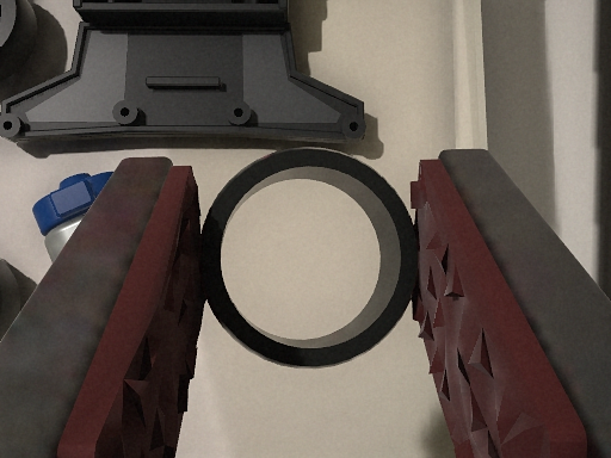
Operator: The black ring near (281, 163) — depth?
A) 26.7 cm
B) 6.7 cm
C) 13.4 cm
D) 3.4 cm
Robot: B) 6.7 cm
Operator: Could you estimate how far the spot at (314, 69) is from the camera?
A) 25.7 cm
B) 15.1 cm
Robot: B) 15.1 cm
Operator: Is the camera closer to the spot at (19, 257) than to the spot at (491, 415)?
A) No
B) Yes
Robot: A) No
Operator: Depth to the black plastic model chassis near (123, 66), please.
A) 4.7 cm
B) 14.5 cm
C) 8.3 cm
Robot: B) 14.5 cm
Operator: How much distance separates the camera from the spot at (19, 242)?
A) 14.5 cm
B) 22.7 cm
C) 9.2 cm
D) 5.9 cm
Robot: A) 14.5 cm
Operator: camera distance: the spot at (329, 252) less than the spot at (415, 309)?
A) No
B) Yes
Robot: A) No
Operator: what depth is the spot at (11, 100) at
A) 14.2 cm
B) 7.0 cm
Robot: A) 14.2 cm
